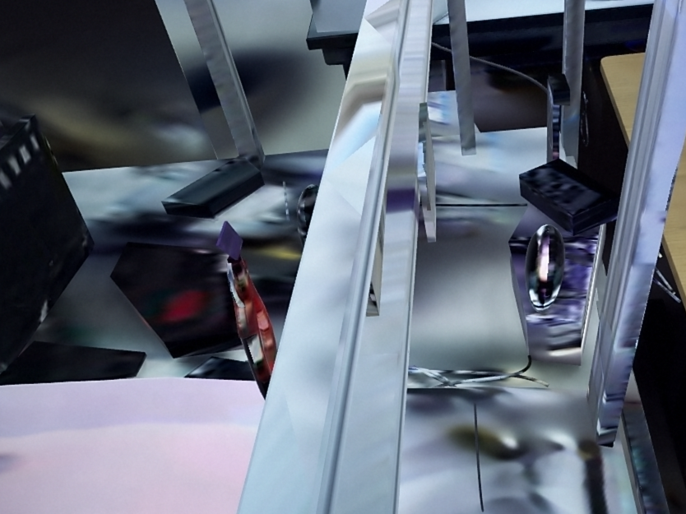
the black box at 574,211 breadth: 3.6 in
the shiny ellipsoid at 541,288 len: 5.1 in
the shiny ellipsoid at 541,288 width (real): 2.3 in
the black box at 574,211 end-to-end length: 6.2 in
